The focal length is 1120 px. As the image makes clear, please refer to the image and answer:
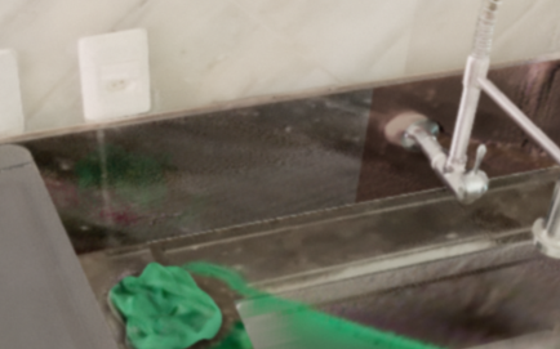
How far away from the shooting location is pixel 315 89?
1441mm

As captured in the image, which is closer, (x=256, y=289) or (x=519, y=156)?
(x=256, y=289)

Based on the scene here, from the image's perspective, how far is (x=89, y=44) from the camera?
127.1 cm

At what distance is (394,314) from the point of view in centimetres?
159.3

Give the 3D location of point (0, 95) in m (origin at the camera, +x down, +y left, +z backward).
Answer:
(-0.090, 0.320, -1.272)

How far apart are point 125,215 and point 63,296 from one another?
55.3 cm

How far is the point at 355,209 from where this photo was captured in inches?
63.14

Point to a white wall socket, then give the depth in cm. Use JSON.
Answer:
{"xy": [124, 80], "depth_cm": 132.1}

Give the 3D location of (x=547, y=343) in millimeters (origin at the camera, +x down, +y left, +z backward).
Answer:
(255, -406, -1743)

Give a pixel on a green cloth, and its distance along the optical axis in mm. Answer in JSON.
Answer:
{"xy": [172, 317], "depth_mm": 1358}

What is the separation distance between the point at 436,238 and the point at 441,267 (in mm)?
40

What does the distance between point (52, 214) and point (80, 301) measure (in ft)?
0.35

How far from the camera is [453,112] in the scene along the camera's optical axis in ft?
5.04

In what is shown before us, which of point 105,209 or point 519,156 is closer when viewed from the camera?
point 105,209

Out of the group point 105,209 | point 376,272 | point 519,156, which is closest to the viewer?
point 105,209

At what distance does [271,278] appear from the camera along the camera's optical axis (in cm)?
148.7

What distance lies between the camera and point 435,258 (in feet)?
5.14

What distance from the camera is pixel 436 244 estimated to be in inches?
61.57

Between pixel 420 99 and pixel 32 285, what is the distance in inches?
28.79
